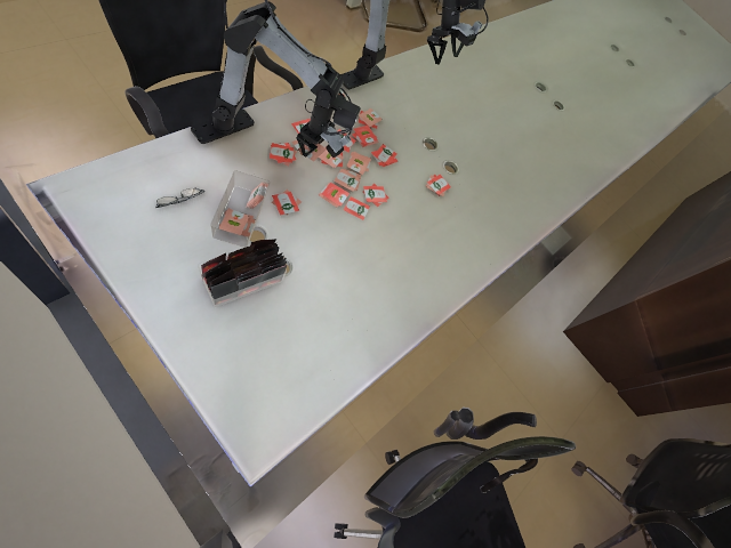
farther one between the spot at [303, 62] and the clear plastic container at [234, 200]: The clear plastic container at [234, 200].
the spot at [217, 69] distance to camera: 1.91m.
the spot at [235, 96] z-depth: 1.25m.
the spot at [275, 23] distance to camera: 1.05m.
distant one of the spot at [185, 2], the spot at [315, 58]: The spot at [185, 2].
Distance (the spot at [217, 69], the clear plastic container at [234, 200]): 0.95m.
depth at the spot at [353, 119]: 1.21m.
